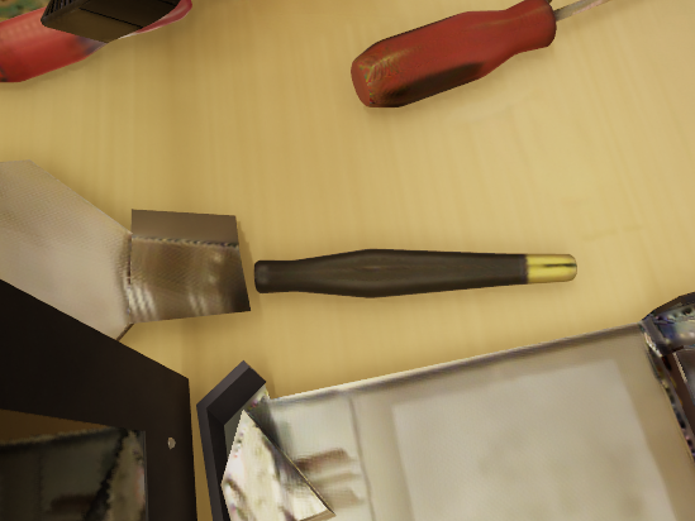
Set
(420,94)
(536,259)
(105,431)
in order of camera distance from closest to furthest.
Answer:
(105,431) < (536,259) < (420,94)

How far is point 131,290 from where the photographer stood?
22.0cm

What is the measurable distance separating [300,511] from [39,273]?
0.117 meters

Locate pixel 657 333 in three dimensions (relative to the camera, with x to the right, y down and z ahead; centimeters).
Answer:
(10.3, 2.4, 21.8)

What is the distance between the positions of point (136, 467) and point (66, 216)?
0.111 m

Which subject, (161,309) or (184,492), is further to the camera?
(161,309)

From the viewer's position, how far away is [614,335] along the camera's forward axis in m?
0.218

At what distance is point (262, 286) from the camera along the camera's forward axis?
22.4 centimetres

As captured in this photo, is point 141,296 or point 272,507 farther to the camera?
point 141,296

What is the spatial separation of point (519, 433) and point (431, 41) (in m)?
0.146

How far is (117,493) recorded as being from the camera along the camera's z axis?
0.143 metres

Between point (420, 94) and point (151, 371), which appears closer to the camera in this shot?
point (151, 371)

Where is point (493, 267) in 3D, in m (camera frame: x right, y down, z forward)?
(0.050, 0.002, 0.224)

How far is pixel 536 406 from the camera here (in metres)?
0.209

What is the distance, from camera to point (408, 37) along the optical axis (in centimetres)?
25.1

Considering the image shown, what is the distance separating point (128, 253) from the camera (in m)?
0.227

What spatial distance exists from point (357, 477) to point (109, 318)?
9.5 cm

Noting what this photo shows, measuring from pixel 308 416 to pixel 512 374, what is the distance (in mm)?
67

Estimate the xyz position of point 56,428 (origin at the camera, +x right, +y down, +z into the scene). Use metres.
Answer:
(-0.053, 0.031, 0.122)

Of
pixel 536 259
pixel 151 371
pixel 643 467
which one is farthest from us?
pixel 536 259

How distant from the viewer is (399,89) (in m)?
0.250

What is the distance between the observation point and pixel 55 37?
262 mm

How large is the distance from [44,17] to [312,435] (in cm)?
17.6
